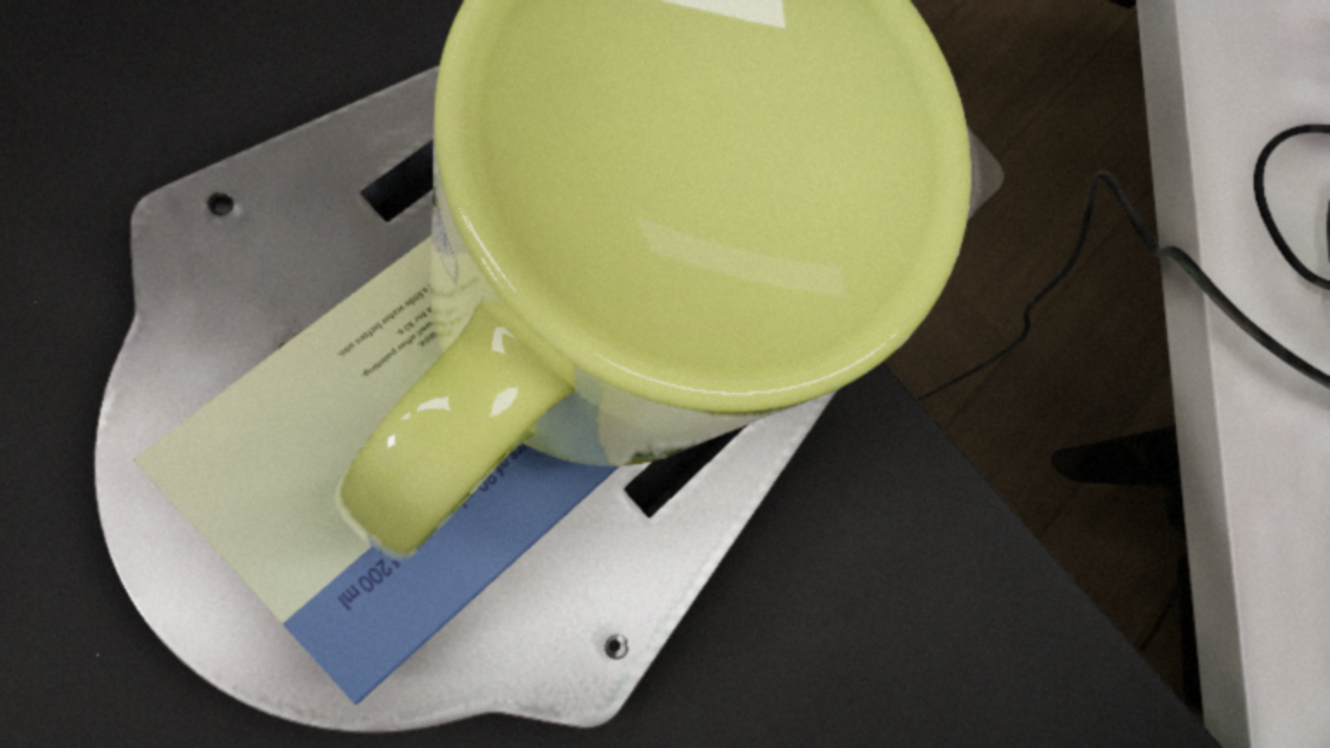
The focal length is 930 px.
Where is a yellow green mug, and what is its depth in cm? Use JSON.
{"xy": [660, 281], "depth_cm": 13.4}
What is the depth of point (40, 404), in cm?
25.3
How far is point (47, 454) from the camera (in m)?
0.251
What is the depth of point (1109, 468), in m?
1.138
